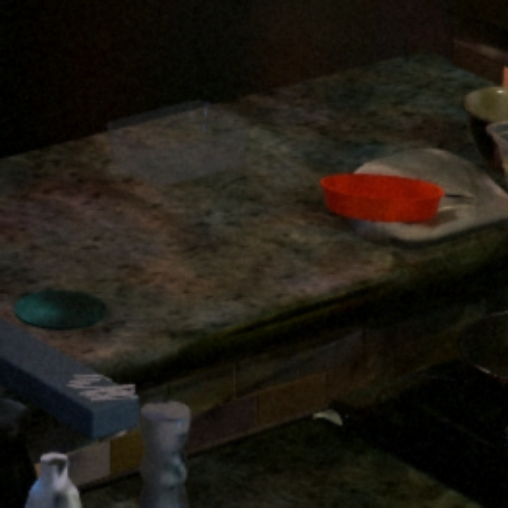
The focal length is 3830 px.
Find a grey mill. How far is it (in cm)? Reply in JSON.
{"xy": [174, 427], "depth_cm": 394.7}
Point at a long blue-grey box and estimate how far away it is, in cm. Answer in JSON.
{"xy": [95, 402], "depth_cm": 390.3}
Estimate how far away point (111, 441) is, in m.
4.17
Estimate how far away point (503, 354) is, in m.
4.39
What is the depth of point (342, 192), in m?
4.40
